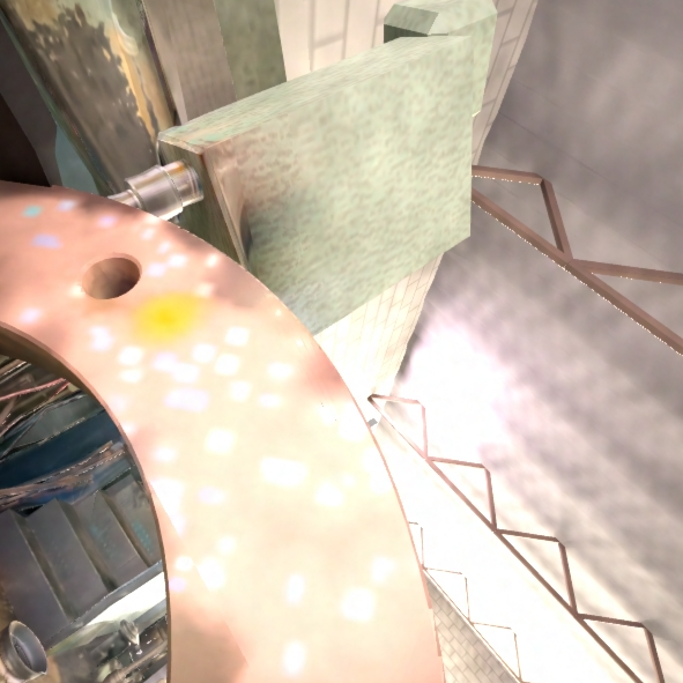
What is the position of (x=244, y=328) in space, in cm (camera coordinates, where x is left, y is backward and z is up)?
(2.3, -10.7, 0.3)

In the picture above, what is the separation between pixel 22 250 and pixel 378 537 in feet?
0.376

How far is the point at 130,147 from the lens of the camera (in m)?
0.795

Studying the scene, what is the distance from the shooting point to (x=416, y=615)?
2.94 inches

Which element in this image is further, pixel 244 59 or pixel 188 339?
pixel 244 59

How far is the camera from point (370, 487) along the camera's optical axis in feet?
0.286

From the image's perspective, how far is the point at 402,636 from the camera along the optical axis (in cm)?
7.3

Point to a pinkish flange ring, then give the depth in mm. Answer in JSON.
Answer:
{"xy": [208, 391], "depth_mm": 97}

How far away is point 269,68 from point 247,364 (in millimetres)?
959

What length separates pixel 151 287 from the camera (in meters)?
0.113

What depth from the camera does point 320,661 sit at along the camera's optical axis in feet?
0.230

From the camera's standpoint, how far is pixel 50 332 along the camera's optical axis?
0.104m

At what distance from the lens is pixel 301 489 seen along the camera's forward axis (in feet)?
0.282

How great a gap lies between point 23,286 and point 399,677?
0.119 metres

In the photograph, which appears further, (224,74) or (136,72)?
(224,74)

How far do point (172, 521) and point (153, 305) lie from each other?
53 mm

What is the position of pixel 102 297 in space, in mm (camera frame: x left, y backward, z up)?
(67, -125, 12)
